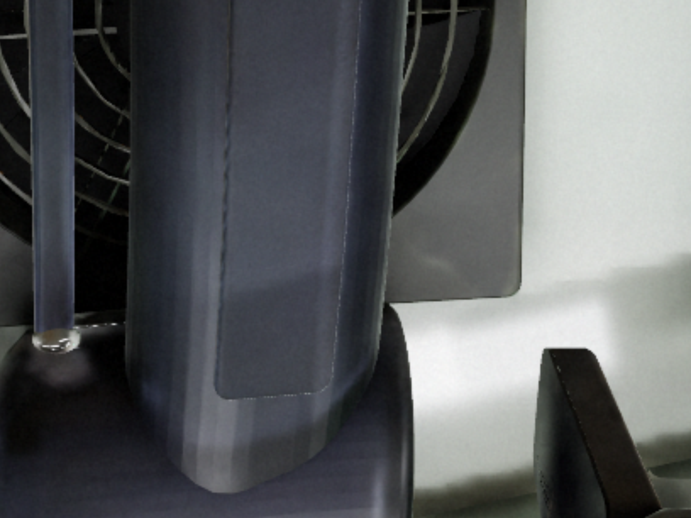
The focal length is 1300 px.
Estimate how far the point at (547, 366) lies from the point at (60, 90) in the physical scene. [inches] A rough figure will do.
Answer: My estimate is 4 in.
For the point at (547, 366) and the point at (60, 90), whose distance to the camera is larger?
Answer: The point at (60, 90), it's more distant.
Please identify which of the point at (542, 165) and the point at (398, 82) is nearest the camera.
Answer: The point at (398, 82) is in front.
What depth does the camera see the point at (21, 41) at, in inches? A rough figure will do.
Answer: Around 10 in.
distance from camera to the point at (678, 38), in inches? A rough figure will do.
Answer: Approximately 10 in.
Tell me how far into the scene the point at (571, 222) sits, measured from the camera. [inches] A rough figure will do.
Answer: It's roughly 11 in from the lens.
